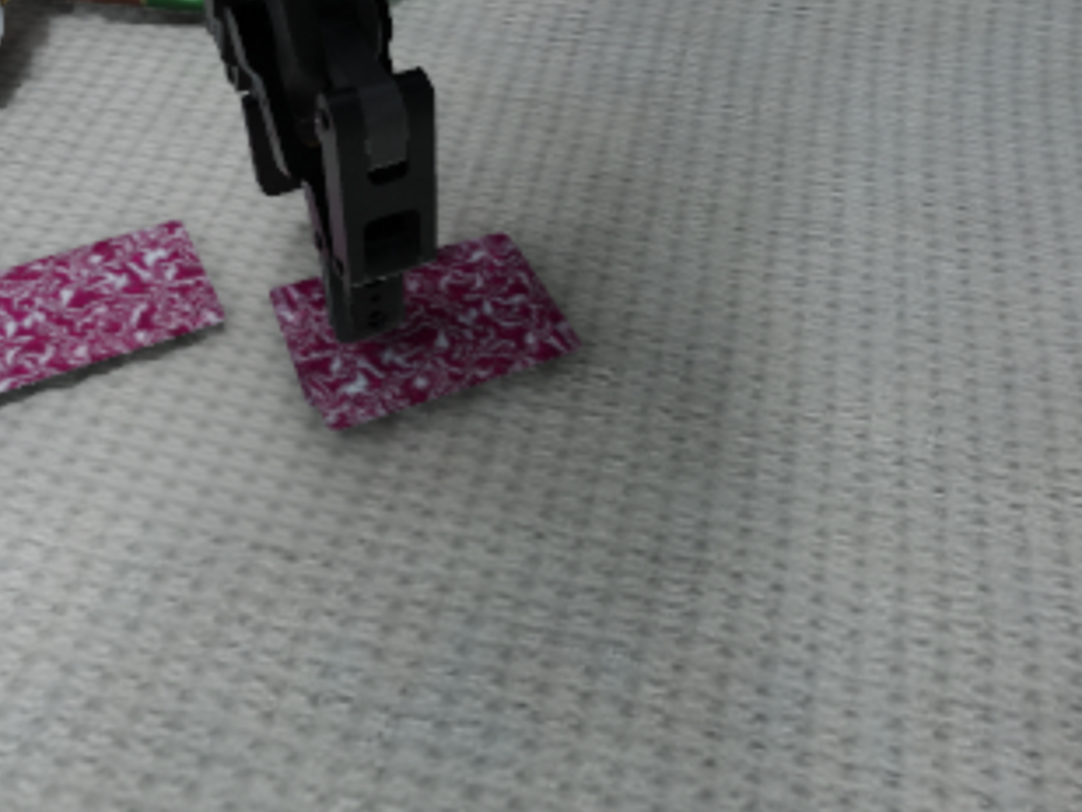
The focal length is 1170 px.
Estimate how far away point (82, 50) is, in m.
0.495
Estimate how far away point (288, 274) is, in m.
0.407
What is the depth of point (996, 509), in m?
0.344
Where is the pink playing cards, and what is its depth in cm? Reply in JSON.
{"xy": [36, 316], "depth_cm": 38.7}
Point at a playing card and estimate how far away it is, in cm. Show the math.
Pixel: (467, 309)
Opposite edges: (301, 372), (545, 291)
Apparent size = sqrt((545 - 301)^2 + (372 - 291)^2) = 257 px
True size: about 8.6 cm
Depth = focal length * true size / apparent size = 1170 * 8.6 / 257 = 39.2 cm
